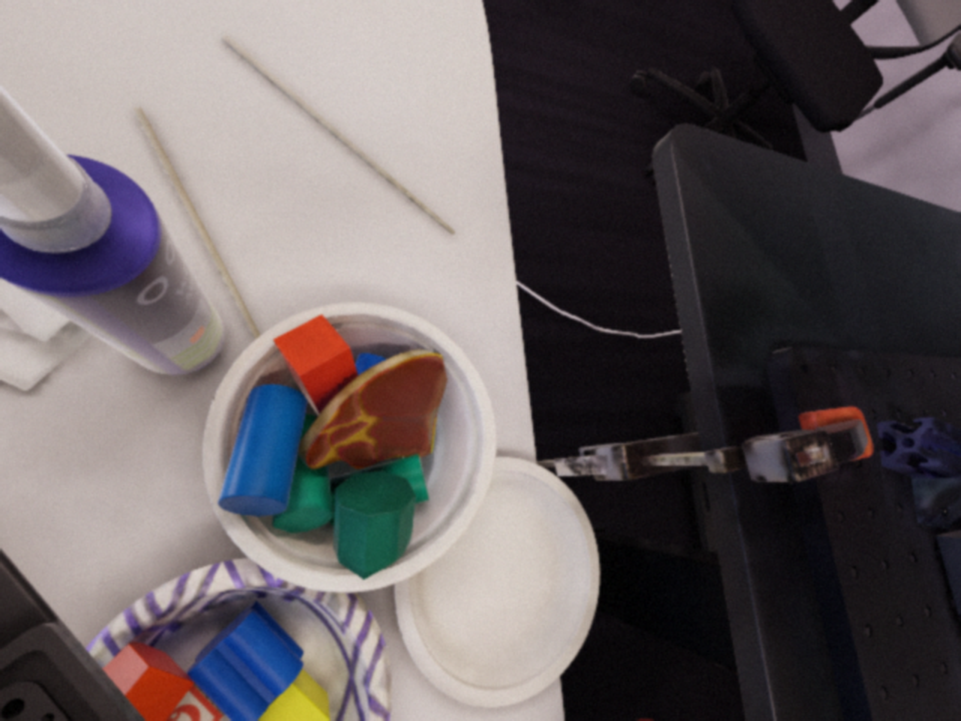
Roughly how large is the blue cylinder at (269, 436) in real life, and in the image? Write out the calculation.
Real span: about 6.3 cm
Opposite edges: (250, 515), (282, 386)
Apparent span = sqrt((282 - 250)^2 + (515 - 386)^2) = 133 px
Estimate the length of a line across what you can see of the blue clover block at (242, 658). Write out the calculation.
Real span: about 4.6 cm
Opposite edges: (217, 634), (279, 695)
Apparent span = sqrt((279 - 217)^2 + (695 - 634)^2) = 87 px
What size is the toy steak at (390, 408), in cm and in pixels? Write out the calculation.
Real span: about 8.0 cm
Opposite edges: (312, 424), (441, 398)
Apparent span = sqrt((441 - 312)^2 + (424 - 398)^2) = 132 px
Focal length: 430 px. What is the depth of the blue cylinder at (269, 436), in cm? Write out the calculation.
Distance from the camera = focal length * real span / apparent span = 430 * 6.3 / 133 = 20.4 cm
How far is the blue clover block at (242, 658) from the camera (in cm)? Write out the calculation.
Distance from the camera = focal length * real span / apparent span = 430 * 4.6 / 87 = 22.7 cm
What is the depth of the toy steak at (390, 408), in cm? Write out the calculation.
Distance from the camera = focal length * real span / apparent span = 430 * 8.0 / 132 = 26.1 cm
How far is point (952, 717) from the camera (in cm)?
20.9
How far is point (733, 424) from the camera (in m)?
0.220
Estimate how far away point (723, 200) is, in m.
0.263
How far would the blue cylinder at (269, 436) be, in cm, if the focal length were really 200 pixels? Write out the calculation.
Distance from the camera = focal length * real span / apparent span = 200 * 6.3 / 133 = 9.5 cm
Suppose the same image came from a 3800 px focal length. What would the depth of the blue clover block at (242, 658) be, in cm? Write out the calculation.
Distance from the camera = focal length * real span / apparent span = 3800 * 4.6 / 87 = 200.9 cm
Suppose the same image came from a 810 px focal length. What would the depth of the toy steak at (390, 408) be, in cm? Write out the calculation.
Distance from the camera = focal length * real span / apparent span = 810 * 8.0 / 132 = 49.1 cm
